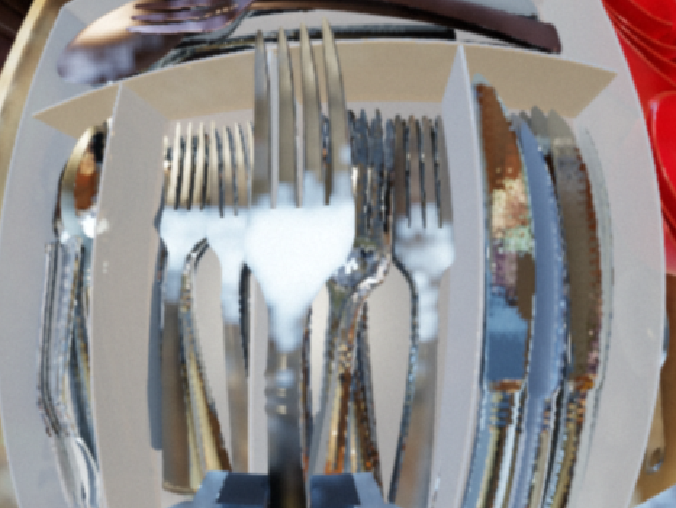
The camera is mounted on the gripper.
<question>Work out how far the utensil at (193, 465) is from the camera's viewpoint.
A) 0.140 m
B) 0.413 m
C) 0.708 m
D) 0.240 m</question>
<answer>A</answer>
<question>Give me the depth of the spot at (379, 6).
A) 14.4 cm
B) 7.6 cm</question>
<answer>A</answer>
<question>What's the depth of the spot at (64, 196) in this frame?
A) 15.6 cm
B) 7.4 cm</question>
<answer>A</answer>
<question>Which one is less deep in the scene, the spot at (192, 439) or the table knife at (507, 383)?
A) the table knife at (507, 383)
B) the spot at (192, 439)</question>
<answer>A</answer>
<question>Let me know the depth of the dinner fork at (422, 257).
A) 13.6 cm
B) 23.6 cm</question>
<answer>A</answer>
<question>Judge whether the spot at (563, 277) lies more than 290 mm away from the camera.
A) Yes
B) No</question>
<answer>B</answer>
